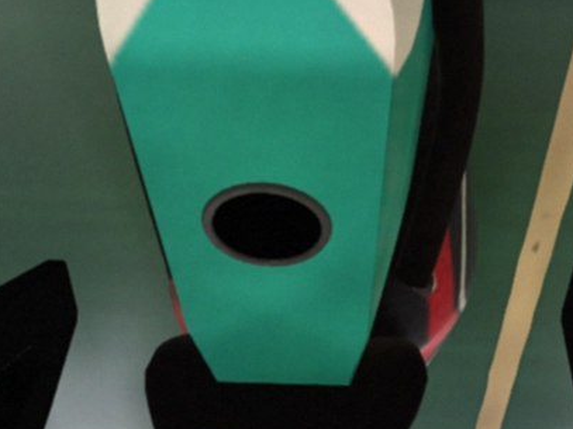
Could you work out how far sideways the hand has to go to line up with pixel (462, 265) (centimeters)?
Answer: right by 3.1 centimeters
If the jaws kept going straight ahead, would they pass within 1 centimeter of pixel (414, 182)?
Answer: nope
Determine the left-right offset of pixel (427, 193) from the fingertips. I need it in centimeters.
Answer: right by 1.9 centimeters
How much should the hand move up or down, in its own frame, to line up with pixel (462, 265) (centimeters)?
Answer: down by 1.8 centimeters
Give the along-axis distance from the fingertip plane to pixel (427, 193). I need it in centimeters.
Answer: 0.6 centimeters
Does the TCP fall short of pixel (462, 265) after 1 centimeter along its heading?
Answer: yep
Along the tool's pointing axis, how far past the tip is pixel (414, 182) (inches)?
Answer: 0.5 inches
